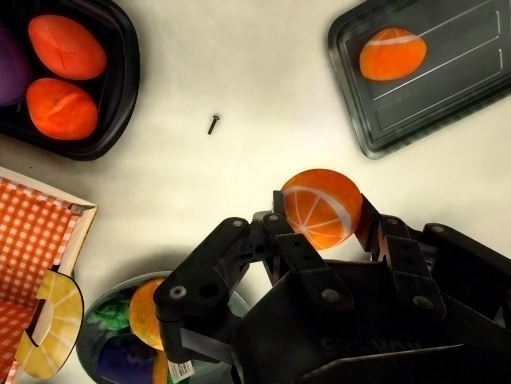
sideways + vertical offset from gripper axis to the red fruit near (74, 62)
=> left 202 millimetres; up 94 millimetres
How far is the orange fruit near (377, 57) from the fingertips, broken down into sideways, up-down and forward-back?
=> right 68 millimetres; up 101 millimetres; forward 114 millimetres
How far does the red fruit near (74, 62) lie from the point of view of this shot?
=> about 214 millimetres
